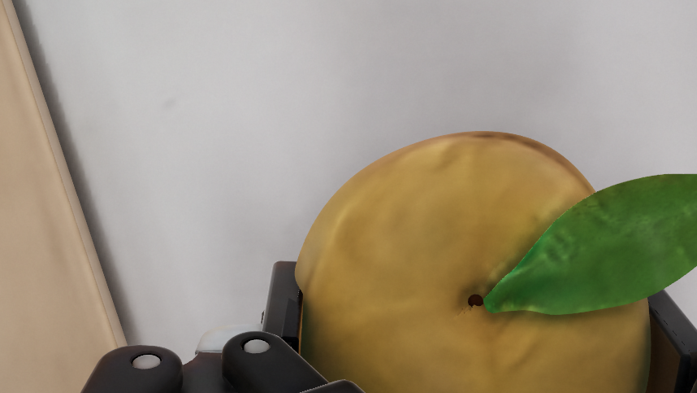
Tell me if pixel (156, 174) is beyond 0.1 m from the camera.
yes
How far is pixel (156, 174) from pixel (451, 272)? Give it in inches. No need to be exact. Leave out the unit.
5
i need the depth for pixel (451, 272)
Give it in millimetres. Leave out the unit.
173
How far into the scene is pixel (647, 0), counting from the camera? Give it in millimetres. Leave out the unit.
299
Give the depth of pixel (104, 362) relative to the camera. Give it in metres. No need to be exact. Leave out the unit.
0.15
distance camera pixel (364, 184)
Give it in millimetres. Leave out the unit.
180
